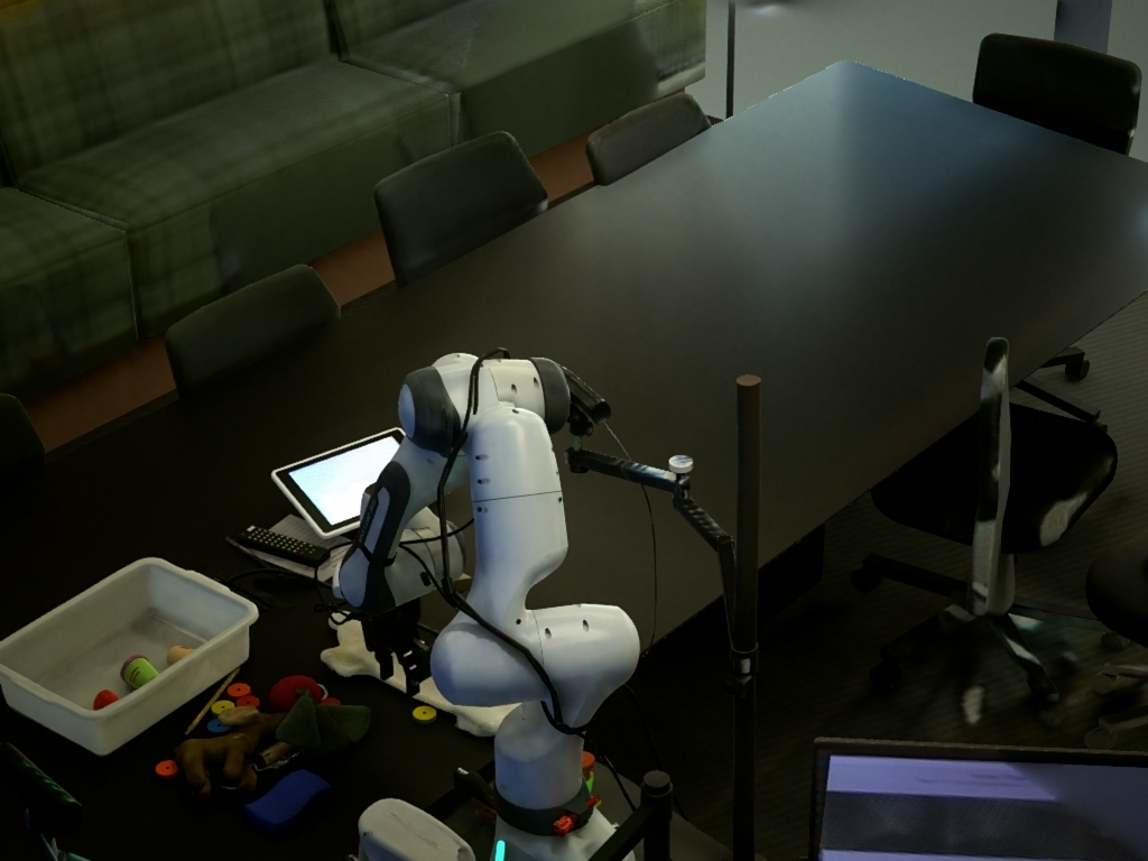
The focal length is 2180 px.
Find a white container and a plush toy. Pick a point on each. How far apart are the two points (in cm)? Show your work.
White container: at (84, 653), depth ~ 348.3 cm
Plush toy: at (312, 728), depth ~ 324.3 cm
Gap in the image plane ~ 40.2 cm
Depth gap = 348.3 - 324.3 = 24.0 cm
Total distance = sqrt(gap in the image plane**2 + depth gap**2) = sqrt(40.2**2 + 24.0**2) = 46.8 cm
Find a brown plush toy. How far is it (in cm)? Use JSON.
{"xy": [235, 747], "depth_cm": 320.2}
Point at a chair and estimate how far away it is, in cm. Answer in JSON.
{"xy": [1033, 454], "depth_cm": 449.4}
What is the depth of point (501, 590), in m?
2.603
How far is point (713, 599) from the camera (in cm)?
361.5
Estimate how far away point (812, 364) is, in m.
4.322
